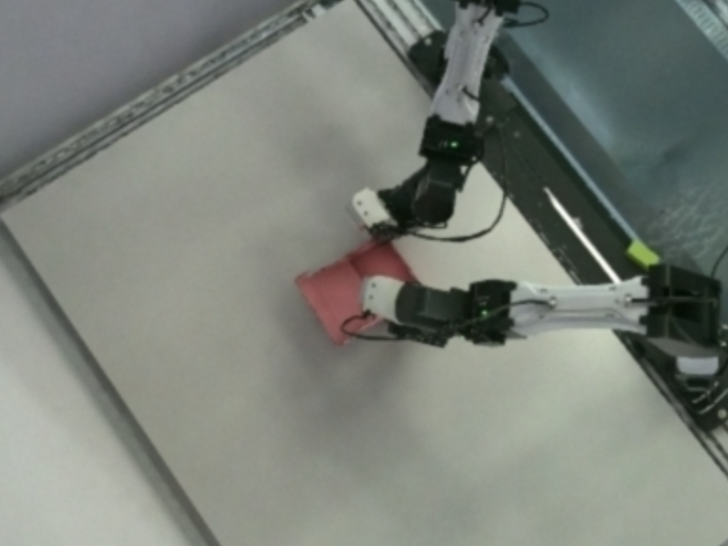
What is the distance between the camera and point column 220, row 159? Reply in plain English.
I'd say 157 cm.
Give me the direct distance from point column 101, row 55 to point column 150, row 57. Reply in plain English.
I'd say 11 cm.
What depth does the camera see point column 150, row 57 at? Reply in plain English.
Its depth is about 157 cm.
Taking 300 cm as the threshold, is point column 545, row 70 beyond it from the camera?
no
Point column 101, row 55 is how far from the camera? Reply in plain English.
147 cm, roughly.
So how far away from us is point column 265, row 469 in this picture? Reply in plain English.
Its depth is about 144 cm.
Could you estimate how far point column 462, row 526 is from the camera? Reply in plain English.
The depth is 143 cm.
